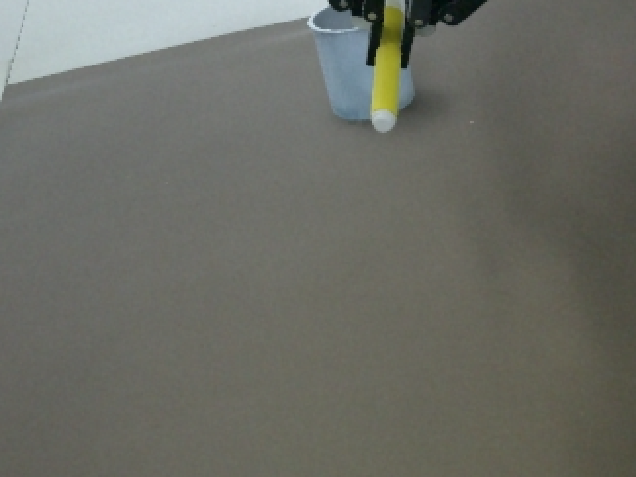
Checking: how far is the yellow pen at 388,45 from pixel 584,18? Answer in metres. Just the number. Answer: 0.65
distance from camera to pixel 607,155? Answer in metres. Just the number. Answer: 1.13
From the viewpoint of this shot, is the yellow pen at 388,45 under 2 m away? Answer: Yes.
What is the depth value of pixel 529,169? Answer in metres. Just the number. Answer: 1.14
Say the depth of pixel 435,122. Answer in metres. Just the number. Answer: 1.26
